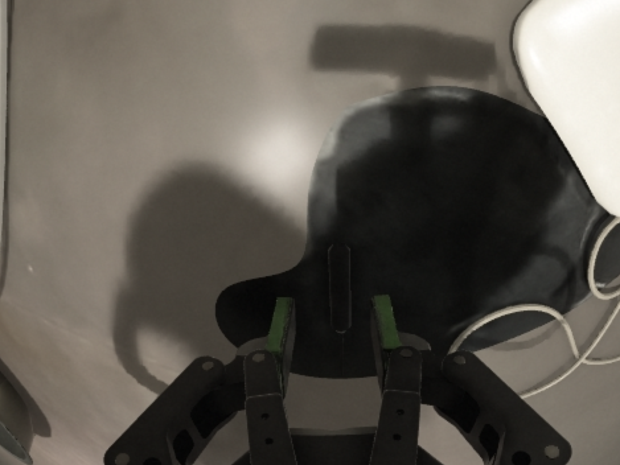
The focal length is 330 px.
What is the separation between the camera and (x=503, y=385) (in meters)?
0.09

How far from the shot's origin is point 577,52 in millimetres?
98

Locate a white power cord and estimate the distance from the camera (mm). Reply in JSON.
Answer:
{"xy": [508, 309], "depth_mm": 172}

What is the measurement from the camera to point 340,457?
2.98 inches

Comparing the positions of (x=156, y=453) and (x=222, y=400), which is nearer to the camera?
(x=156, y=453)

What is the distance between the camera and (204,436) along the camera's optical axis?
0.335 ft

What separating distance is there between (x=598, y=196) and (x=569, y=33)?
0.09 meters

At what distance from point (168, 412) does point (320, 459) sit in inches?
1.96

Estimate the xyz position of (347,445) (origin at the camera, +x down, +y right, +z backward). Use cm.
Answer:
(6.1, 0.9, -7.9)

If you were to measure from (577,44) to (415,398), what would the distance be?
0.16 metres

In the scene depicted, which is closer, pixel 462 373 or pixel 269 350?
pixel 462 373

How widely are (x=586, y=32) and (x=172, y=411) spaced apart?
22.4 cm

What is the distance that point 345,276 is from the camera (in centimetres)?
16.2

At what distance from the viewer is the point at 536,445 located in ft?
0.20

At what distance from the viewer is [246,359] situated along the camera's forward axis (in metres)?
0.11

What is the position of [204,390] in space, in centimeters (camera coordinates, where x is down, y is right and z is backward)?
(5.4, -3.7, -10.1)

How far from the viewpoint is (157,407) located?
0.09 meters

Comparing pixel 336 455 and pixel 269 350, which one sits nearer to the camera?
pixel 336 455

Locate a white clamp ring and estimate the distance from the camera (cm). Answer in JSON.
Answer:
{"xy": [0, 157], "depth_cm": 15.6}
